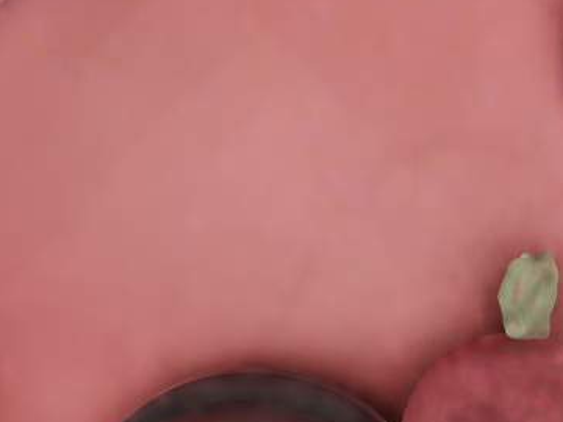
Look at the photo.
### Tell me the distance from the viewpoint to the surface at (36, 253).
17.1 cm

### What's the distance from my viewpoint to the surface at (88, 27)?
16.3 cm

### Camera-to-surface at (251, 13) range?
15.5 cm

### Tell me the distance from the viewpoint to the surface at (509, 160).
14.4 cm

